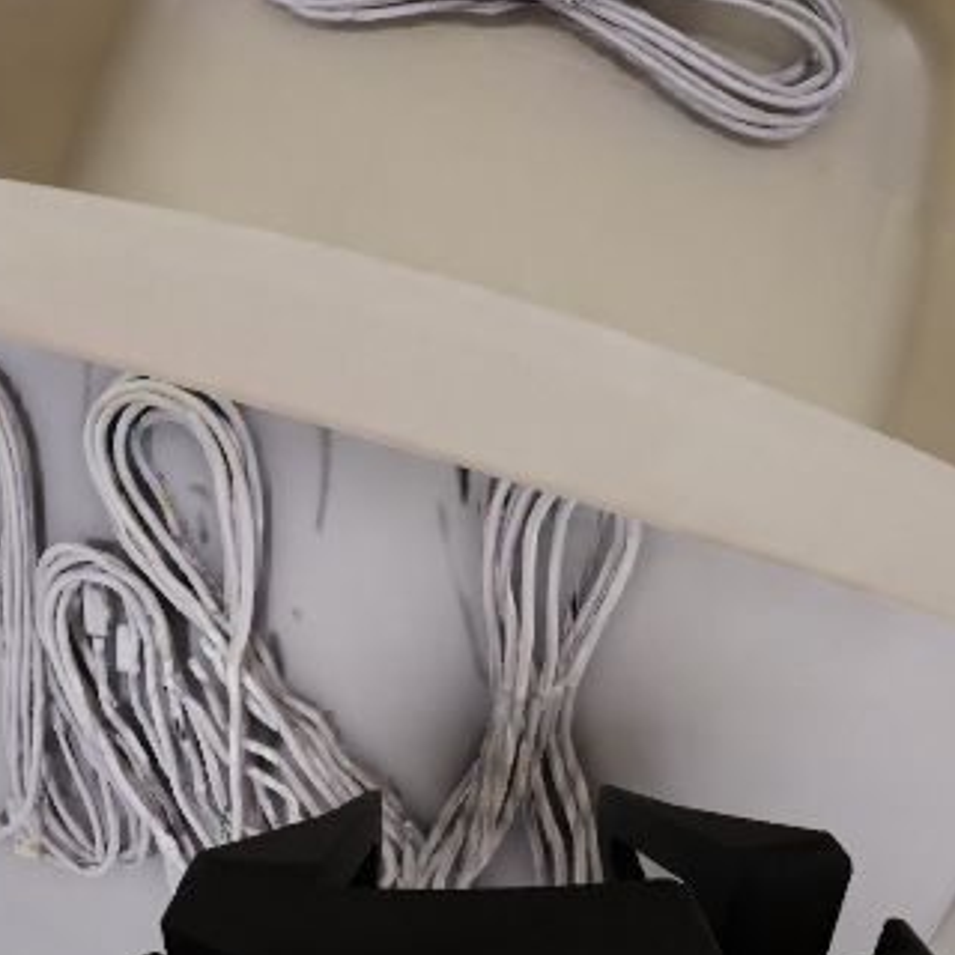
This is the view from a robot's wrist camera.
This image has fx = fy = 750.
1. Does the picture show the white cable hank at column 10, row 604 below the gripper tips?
No.
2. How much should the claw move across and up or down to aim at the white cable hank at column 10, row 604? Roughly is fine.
Adjust 15 centimeters to the left and 3 centimeters up.
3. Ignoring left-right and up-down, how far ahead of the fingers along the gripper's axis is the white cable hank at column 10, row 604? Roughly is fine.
5 centimeters from the fingertips.
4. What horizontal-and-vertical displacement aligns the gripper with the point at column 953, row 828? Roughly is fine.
Roughly 20 centimeters to the right and 7 centimeters down.
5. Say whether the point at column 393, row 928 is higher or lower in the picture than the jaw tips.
In the picture, the point at column 393, row 928 appears lower than the jaw tips.
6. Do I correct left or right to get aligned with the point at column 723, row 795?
Going by the photo, right.
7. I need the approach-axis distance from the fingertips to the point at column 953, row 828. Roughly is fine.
Around 6 centimeters forward.
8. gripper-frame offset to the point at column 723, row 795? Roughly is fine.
The TCP reaches the point at column 723, row 795 after a tool-frame translation of 9 centimeters to the right, 4 centimeters down and 6 centimeters forward.
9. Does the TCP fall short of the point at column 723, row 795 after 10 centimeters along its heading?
No
